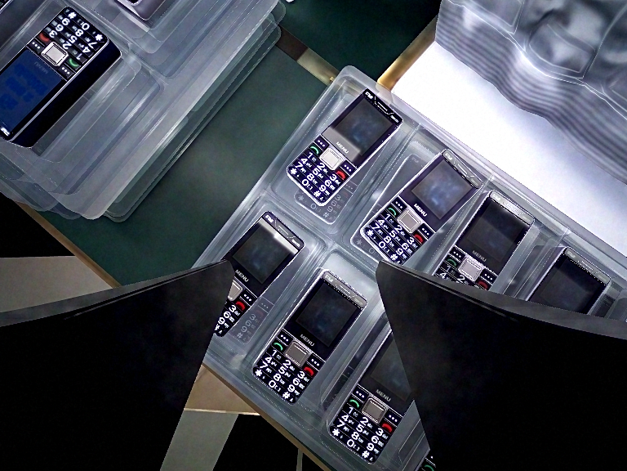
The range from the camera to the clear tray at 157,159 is 22.8 cm.
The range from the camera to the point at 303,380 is 18.4 cm.
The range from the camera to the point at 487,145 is 23.6 cm.
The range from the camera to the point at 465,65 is 24.4 cm.
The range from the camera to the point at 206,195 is 25.3 cm.
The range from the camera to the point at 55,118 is 17.4 cm.
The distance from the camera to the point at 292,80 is 26.3 cm.
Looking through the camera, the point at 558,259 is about 19.1 cm away.
